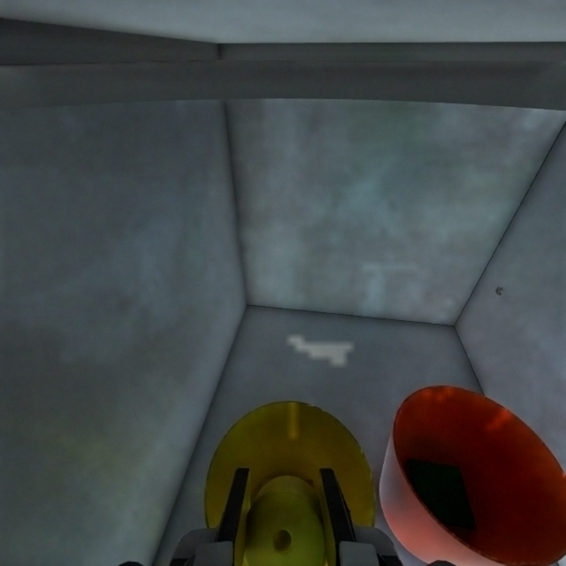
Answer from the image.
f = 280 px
the surface at (73, 119) observed depth (inches): 4
the surface at (164, 341) camera distance (inches): 6
depth at the surface at (58, 401) (inches): 4
the surface at (88, 394) depth (from camera) (inches): 4
camera range gap the surface at (506, 191) over the surface at (107, 123) (inches): 5
range to the surface at (317, 346) (inches): 12
